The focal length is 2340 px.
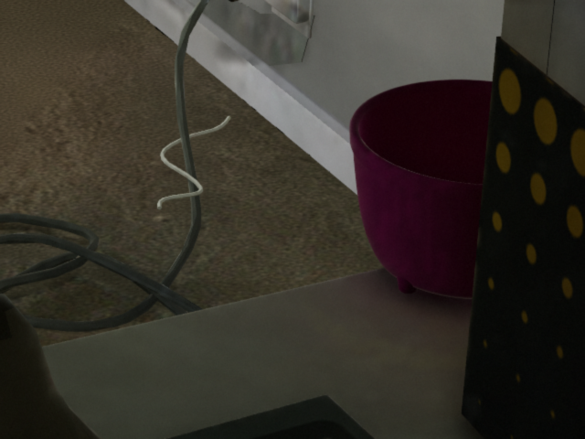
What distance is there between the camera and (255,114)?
224.0 cm

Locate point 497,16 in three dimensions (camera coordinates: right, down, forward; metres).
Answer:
(0.164, -0.162, 1.871)

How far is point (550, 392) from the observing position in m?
0.452

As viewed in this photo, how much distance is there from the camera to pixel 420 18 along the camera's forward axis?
1.975 meters

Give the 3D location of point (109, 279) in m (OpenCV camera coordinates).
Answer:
(-0.152, 0.050, 1.944)

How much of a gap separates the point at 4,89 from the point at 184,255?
0.387 m

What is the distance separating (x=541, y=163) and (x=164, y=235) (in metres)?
1.583

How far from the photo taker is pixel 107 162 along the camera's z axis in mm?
2136

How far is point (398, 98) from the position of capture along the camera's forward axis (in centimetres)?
55.3

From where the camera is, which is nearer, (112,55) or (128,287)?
(128,287)

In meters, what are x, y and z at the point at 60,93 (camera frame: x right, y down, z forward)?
(-0.224, -0.121, 2.262)

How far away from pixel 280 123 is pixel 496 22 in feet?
1.260

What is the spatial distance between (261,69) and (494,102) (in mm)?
1779

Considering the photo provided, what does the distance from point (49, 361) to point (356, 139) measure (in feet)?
0.280

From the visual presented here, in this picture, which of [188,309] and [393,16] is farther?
[393,16]

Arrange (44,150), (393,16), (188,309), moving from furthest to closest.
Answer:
(44,150), (393,16), (188,309)

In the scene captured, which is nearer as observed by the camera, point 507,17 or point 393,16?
point 507,17

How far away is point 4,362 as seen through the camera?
0.201 metres

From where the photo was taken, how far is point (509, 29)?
0.447 m

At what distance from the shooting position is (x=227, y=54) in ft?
7.484

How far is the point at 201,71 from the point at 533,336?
1.880 meters

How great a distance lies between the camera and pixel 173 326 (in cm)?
52.0

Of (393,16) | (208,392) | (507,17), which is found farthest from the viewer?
(393,16)
